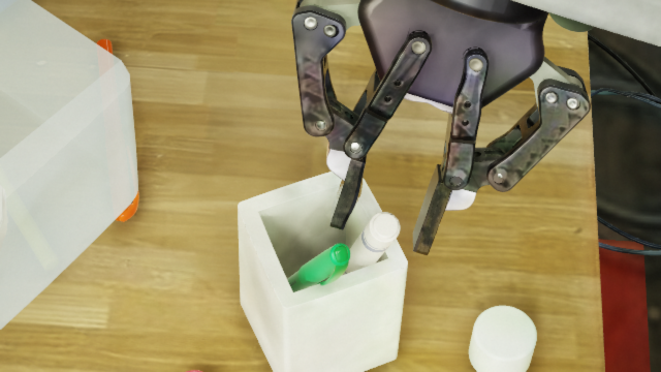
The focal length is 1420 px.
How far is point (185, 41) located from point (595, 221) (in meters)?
0.283

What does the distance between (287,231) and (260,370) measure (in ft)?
0.271

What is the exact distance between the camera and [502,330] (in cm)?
76.3

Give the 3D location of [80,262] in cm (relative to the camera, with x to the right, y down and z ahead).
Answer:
(-14.3, 4.4, 81.1)

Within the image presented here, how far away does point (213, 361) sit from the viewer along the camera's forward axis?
0.777m

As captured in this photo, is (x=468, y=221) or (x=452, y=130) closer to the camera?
(x=452, y=130)

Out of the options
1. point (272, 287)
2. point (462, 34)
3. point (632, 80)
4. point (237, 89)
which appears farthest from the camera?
point (632, 80)

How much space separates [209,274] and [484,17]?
0.288 metres

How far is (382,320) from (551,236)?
0.474ft

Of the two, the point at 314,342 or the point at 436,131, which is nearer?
the point at 314,342

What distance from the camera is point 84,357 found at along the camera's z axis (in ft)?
2.547

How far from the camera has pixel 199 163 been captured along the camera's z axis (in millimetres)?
854

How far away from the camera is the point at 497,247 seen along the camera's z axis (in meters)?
0.825

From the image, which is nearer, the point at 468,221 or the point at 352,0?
the point at 352,0

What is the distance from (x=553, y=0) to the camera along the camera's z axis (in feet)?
1.693

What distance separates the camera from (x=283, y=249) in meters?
0.759

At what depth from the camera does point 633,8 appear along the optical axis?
0.513m

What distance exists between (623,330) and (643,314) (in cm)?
3.5

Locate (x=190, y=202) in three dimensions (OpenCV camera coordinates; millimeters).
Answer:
(-83, 9, 838)

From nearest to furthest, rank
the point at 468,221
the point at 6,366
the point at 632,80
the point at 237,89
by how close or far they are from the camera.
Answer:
the point at 6,366
the point at 468,221
the point at 237,89
the point at 632,80

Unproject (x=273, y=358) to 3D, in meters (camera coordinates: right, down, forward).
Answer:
(-0.031, 0.092, 0.758)

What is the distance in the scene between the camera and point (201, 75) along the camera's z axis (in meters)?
0.894

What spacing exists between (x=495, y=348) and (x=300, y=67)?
0.217m
